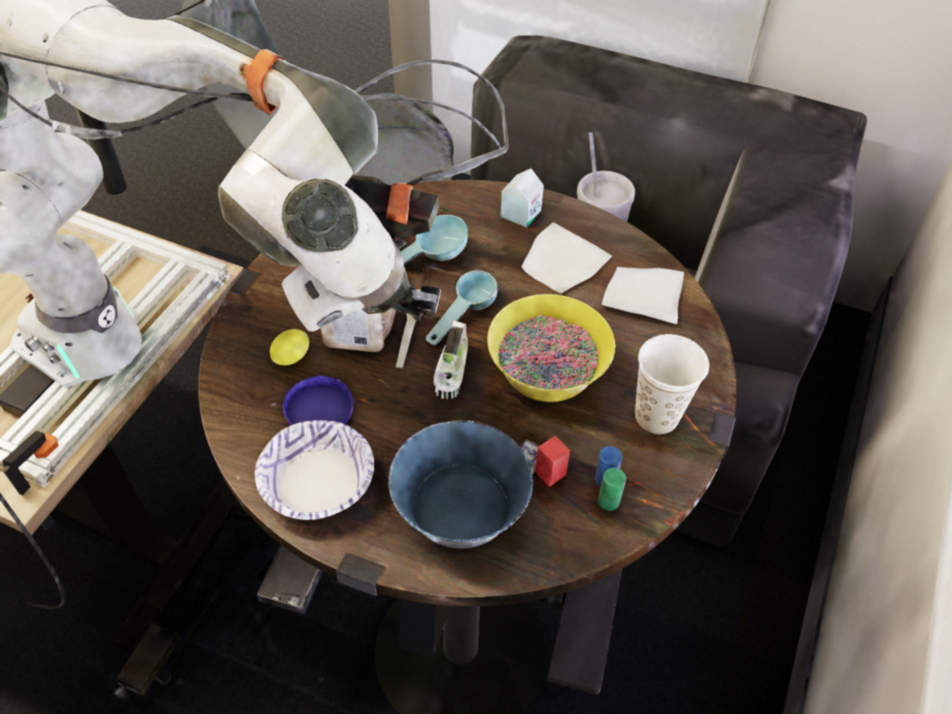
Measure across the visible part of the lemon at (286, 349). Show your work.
True span ≈ 5.9 cm
Edge pixels: (274, 362), (304, 332)
Span in pixels = √((304 - 274)² + (362 - 332)²) = 42 px
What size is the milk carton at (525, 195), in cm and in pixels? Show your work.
True span ≈ 8.4 cm
Edge pixels: (506, 219), (539, 179)
Span in pixels = √((539 - 506)² + (219 - 179)²) = 52 px
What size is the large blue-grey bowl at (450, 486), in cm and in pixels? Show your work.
True span ≈ 16.5 cm
Edge pixels: (413, 434), (507, 527)
Span in pixels = √((507 - 413)² + (527 - 434)²) = 132 px
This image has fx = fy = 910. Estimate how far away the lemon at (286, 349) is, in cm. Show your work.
Depth = focal length × true span / span in pixels = 910 × 5.9 / 42 = 127.8 cm
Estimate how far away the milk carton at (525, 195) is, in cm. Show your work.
Depth = focal length × true span / span in pixels = 910 × 8.4 / 52 = 147.0 cm
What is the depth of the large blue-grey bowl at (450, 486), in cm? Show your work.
Depth = focal length × true span / span in pixels = 910 × 16.5 / 132 = 113.8 cm
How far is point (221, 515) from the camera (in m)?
2.240
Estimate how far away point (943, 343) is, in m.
1.775
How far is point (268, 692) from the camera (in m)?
2.071
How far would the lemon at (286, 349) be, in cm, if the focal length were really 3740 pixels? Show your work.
Depth = focal length × true span / span in pixels = 3740 × 5.9 / 42 = 525.4 cm
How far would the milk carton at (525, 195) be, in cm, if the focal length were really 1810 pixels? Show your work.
Depth = focal length × true span / span in pixels = 1810 × 8.4 / 52 = 292.4 cm
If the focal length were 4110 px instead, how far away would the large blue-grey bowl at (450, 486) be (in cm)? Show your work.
Depth = focal length × true span / span in pixels = 4110 × 16.5 / 132 = 513.8 cm
